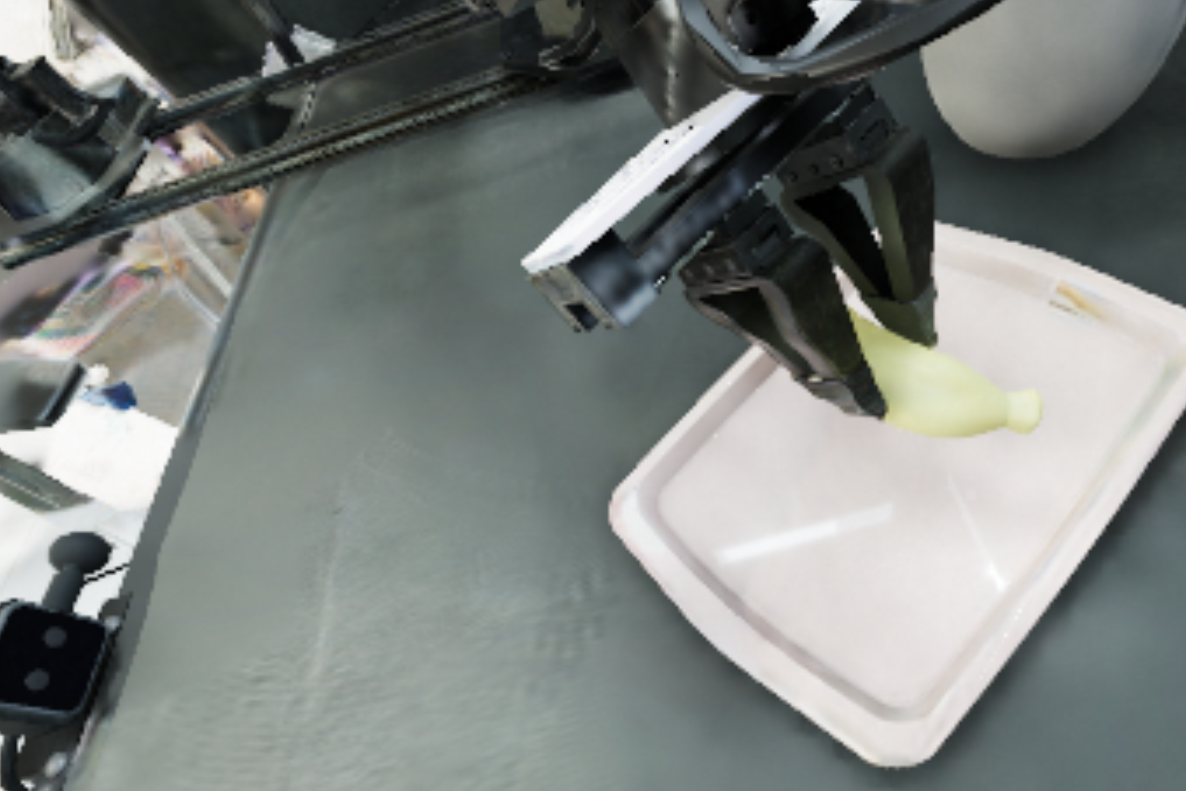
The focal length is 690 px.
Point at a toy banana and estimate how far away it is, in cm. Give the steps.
Position in the image: (953, 390)
Endpoints: (912, 433), (947, 354)
Size in pixels = √((947 − 912)² + (433 − 354)²) = 86 px
Physical size ≈ 2.9 cm
Depth = focal length × physical size / size in pixels = 690 × 2.9 / 86 = 23.3 cm
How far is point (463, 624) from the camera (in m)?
0.289
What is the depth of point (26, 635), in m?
0.291
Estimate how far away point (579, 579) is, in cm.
28.8
